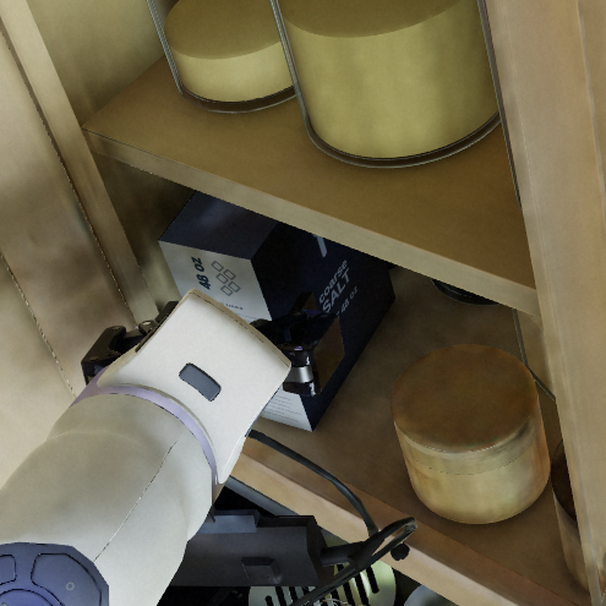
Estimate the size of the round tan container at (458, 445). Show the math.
True span ≈ 10.9 cm
Edges: (452, 345), (488, 522)
Span in pixels = √((488 - 452)² + (522 - 345)²) = 181 px
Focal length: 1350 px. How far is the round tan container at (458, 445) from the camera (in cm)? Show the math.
Depth = focal length × true span / span in pixels = 1350 × 10.9 / 181 = 81.3 cm
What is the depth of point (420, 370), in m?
0.84
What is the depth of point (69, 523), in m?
0.56
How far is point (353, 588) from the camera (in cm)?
113.1
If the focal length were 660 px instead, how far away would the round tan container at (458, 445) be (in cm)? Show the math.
Depth = focal length × true span / span in pixels = 660 × 10.9 / 181 = 39.7 cm
